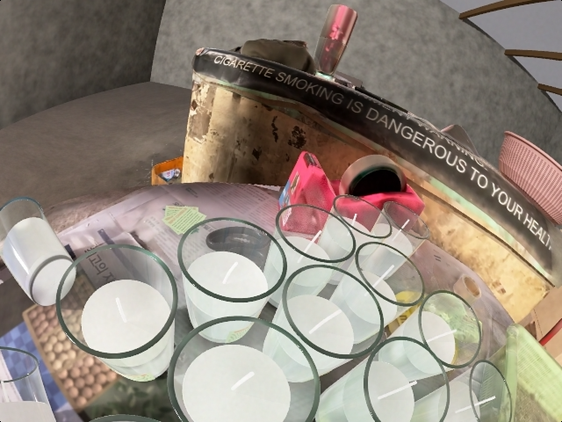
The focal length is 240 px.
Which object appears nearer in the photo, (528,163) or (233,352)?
(233,352)

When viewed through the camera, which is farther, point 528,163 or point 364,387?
point 528,163

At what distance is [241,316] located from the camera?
113 mm

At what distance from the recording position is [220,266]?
6.86 inches

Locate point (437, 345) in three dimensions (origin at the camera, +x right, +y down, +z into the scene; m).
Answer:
(0.136, 0.117, 0.156)

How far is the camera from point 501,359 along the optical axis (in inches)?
6.59

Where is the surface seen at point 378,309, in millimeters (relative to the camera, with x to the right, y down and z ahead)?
(64, 65, 143)

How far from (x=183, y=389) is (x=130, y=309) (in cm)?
5.9

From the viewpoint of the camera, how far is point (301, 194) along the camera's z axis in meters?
0.28

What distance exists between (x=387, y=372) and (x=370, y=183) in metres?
0.23

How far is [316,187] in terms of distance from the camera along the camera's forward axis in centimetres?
28.0

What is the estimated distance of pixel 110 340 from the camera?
0.328 feet

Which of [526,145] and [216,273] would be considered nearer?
[216,273]

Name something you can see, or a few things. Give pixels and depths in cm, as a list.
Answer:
- glass candle (121, 301): 12.2 cm
- khaki cloth (294, 59): 46.8 cm

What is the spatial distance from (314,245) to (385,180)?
0.500ft

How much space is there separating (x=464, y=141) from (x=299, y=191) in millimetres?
407

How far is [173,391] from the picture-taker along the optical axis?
2.86 inches

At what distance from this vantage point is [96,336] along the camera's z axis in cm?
9.7
